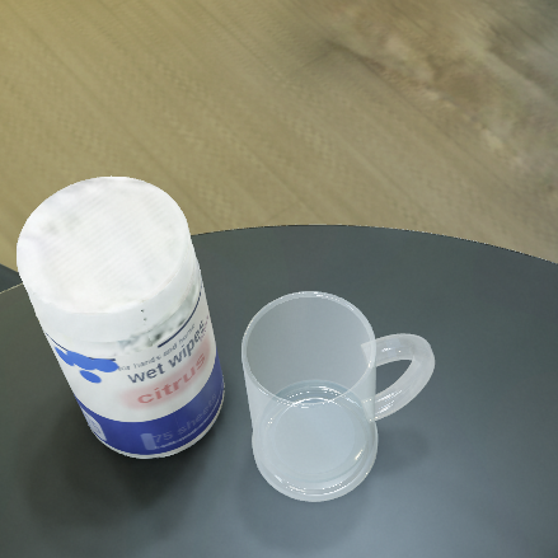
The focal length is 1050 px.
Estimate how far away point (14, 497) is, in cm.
78.1
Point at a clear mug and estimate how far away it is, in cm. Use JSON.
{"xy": [301, 357], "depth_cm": 77.7}
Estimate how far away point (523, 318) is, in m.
0.861
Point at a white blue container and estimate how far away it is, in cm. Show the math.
Position in the image: (125, 322)
Edges: (52, 348), (203, 286)
Size in pixels = √((203 − 52)² + (348 − 286)²) = 163 px
Real size ≈ 10.5 cm
Distance = focal length × real size / size in pixels = 1050 × 10.5 / 163 = 67.6 cm
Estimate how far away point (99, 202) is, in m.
0.667
